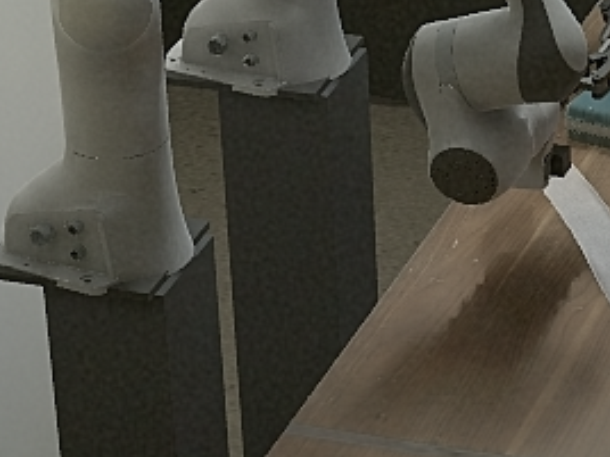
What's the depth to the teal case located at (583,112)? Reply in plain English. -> Roughly 3.44 meters.
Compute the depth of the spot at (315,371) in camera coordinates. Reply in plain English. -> The camera is 3.80 meters from the spot at (315,371).
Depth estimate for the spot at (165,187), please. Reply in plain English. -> Looks like 3.22 meters.
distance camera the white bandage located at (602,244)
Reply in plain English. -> That's 3.25 meters.
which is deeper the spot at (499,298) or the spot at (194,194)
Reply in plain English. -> The spot at (194,194) sits farther back.
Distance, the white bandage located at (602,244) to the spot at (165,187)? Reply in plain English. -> roughly 0.46 meters
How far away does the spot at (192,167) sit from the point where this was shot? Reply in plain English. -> Close to 5.42 meters.
